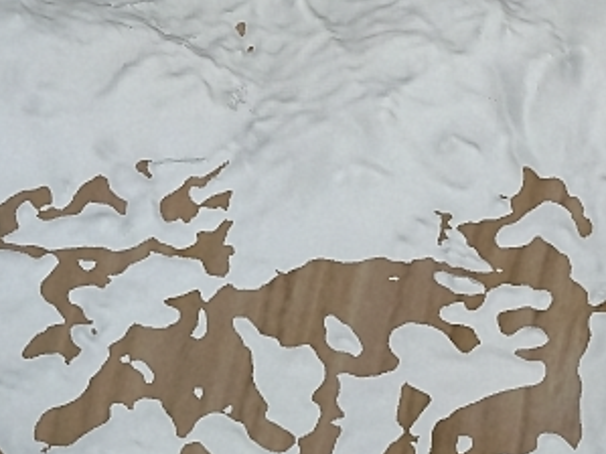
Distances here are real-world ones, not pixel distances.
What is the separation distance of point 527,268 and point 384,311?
0.129 ft

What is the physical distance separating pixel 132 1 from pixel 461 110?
95mm

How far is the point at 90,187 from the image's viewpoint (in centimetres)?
108.4

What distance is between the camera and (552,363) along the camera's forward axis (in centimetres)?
105.6

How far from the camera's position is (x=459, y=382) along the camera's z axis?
1055 millimetres

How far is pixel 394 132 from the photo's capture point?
3.539ft

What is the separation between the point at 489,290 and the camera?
1066 millimetres

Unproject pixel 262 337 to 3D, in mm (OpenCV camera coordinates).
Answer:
(-10, 28, 1063)

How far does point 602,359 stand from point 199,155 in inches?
4.78

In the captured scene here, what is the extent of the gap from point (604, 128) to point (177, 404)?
5.33 inches

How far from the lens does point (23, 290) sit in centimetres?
107.0

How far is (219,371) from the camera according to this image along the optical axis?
1.059 metres

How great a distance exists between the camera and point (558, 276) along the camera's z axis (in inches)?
42.02

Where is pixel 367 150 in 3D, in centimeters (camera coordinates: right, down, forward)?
(1.7, -2.0, 107.9)
